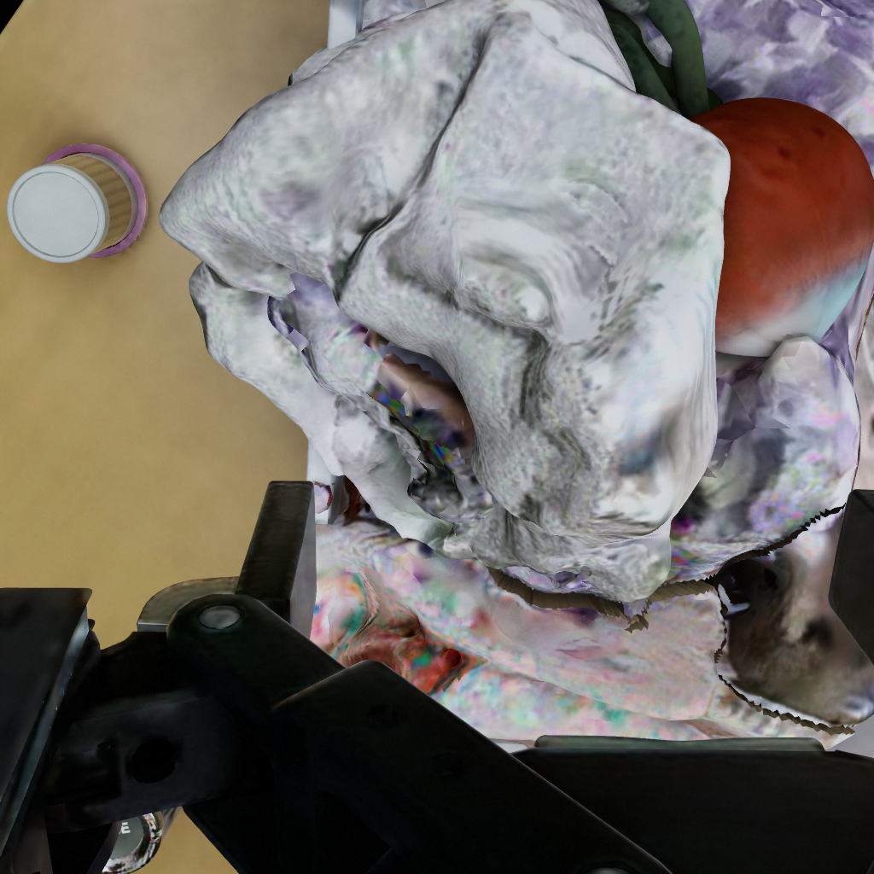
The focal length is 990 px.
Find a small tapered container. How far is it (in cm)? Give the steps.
Pixel: (80, 212)
Opposite edges: (56, 160), (88, 256)
Apparent size = √((88 − 56)² + (256 − 160)²) = 101 px
Real size ≈ 4.0 cm
Distance = focal length × real size / apparent size = 990 × 4.0 / 101 = 39.2 cm
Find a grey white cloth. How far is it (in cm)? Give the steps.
Pixel: (461, 181)
Opposite edges: (297, 68), (699, 481)
Apparent size = √((699 − 297)² + (481 − 68)²) = 576 px
Real size ≈ 15.3 cm
Distance = focal length × real size / apparent size = 990 × 15.3 / 576 = 26.3 cm
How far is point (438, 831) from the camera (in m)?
0.079
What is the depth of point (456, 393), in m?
0.293
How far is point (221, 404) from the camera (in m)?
0.492
